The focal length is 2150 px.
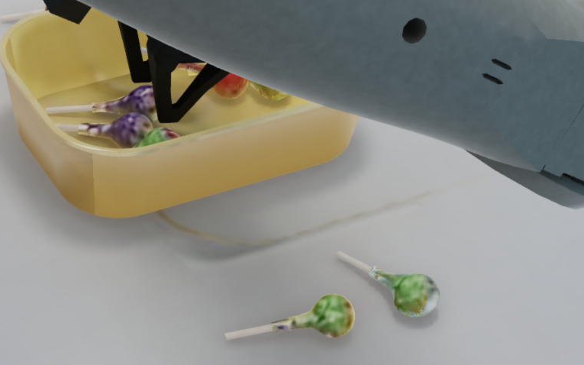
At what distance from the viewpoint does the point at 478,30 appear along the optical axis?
860mm

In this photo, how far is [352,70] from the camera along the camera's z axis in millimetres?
847

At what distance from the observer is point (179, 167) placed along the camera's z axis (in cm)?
138.8

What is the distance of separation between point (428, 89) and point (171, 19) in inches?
4.50

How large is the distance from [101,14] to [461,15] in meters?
0.665

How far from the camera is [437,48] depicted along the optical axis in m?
0.853

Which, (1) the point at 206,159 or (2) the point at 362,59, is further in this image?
(1) the point at 206,159

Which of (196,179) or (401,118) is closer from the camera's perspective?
(401,118)

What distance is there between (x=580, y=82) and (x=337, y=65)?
12.5cm

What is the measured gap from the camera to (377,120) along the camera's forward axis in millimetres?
893

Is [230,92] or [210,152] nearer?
[210,152]

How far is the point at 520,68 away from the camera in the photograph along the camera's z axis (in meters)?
0.884

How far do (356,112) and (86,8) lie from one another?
0.524m

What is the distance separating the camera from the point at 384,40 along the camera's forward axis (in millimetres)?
840

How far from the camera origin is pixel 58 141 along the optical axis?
136.9cm

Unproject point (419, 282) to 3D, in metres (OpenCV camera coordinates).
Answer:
(0.080, 0.063, 1.347)

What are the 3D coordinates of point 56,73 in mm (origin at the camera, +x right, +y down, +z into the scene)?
(-163, -75, 1489)

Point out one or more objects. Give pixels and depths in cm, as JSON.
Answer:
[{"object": "green lollipop", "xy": [421, 295], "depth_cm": 134.3}, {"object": "purple lollipop", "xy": [137, 126], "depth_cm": 144.5}]
